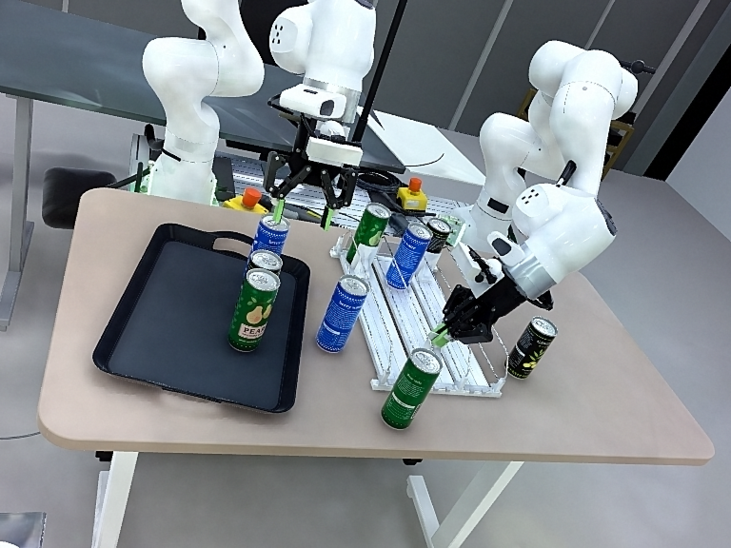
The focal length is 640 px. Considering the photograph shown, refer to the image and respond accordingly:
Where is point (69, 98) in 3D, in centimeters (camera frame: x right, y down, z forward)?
(-72.4, -42.9, 157.2)

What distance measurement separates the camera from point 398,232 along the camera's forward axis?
1.75 meters

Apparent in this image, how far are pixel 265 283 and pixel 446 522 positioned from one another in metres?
1.15

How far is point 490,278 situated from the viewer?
100.3cm

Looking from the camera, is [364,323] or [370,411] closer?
[370,411]

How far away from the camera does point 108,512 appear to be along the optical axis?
4.407 ft

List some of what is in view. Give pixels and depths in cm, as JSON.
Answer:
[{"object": "black soda can", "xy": [520, 369], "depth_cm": 119.7}, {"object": "black serving tray", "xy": [169, 298], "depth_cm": 105.6}, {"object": "green soda can", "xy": [247, 334], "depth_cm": 99.0}, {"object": "blue water can", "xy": [342, 302], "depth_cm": 102.7}]

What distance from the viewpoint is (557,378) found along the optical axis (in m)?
1.26

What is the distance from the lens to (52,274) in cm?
229.6

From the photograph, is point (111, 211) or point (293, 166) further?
point (111, 211)

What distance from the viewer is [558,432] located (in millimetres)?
1130

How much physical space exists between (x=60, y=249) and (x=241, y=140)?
3.542ft

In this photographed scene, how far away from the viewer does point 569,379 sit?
127.2cm

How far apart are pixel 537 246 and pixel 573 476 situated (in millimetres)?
1646

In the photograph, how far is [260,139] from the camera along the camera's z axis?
5.772ft

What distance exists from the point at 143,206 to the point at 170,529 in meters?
0.94

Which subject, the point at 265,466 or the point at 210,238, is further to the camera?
the point at 265,466

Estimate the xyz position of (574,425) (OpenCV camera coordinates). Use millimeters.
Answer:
(376, 274, 1161)
